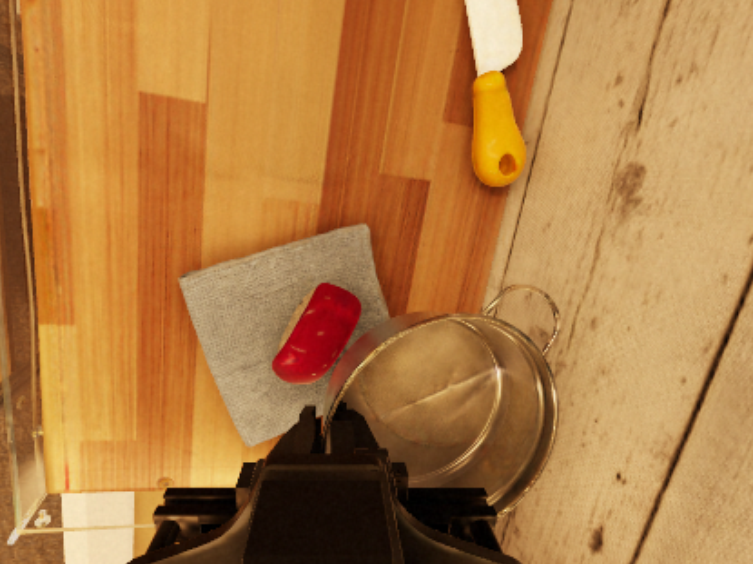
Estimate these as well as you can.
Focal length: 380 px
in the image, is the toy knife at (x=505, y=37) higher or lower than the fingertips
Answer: higher
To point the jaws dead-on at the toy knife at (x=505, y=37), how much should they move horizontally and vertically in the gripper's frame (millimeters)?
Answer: right by 87 / up by 165
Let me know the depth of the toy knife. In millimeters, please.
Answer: 187
